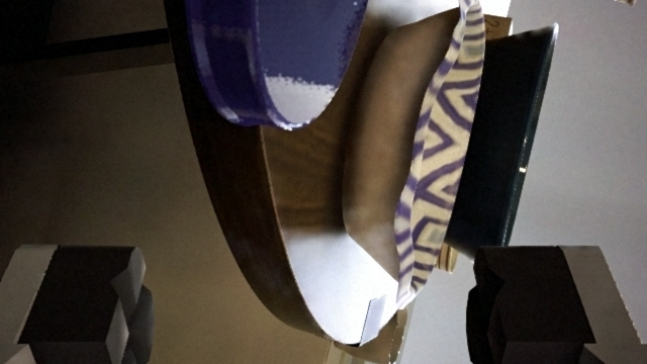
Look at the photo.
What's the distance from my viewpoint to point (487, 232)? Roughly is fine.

around 44 centimetres

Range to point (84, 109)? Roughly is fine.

around 136 centimetres

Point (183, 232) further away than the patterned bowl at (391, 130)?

yes

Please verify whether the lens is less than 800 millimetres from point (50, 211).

no

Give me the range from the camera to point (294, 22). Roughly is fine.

around 18 centimetres

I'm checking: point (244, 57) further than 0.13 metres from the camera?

yes

